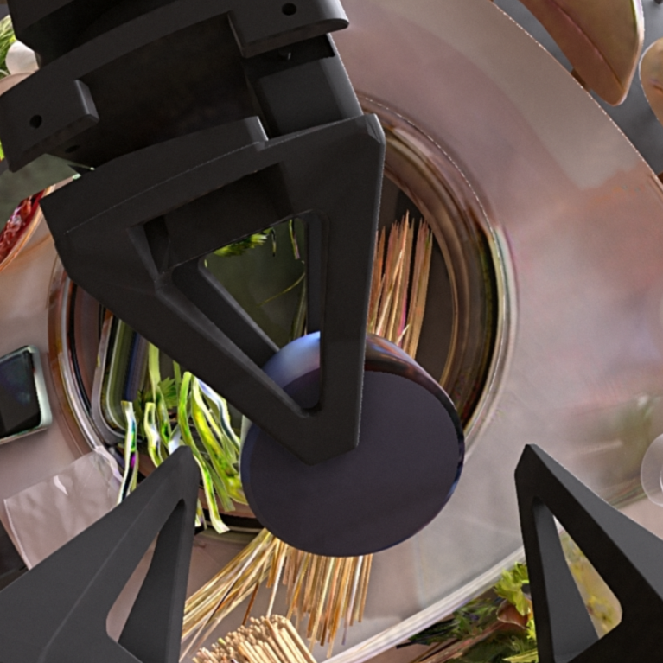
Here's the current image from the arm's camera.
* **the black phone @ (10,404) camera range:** 0.35m
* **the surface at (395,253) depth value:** 0.37m
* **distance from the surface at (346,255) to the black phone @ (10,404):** 0.41m
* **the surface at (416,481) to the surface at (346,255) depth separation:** 0.03m
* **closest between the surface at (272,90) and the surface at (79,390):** the surface at (272,90)
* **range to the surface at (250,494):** 0.12m
